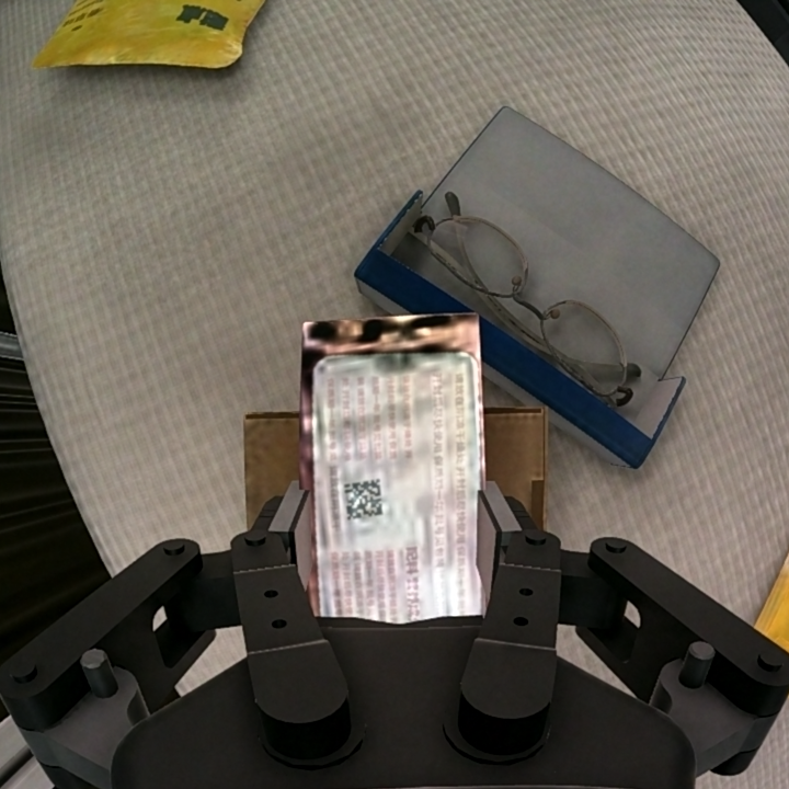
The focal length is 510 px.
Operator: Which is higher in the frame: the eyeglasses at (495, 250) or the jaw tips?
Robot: In the frame, the eyeglasses at (495, 250) appears higher than the jaw tips.
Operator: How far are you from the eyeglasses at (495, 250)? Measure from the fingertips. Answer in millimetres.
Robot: Distance is 143 mm.
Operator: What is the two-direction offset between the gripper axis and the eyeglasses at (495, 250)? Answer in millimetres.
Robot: Move the gripper 51 mm to the right and 87 mm up.
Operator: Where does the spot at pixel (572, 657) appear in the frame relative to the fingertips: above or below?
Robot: In the frame, the spot at pixel (572, 657) is below the fingertips.
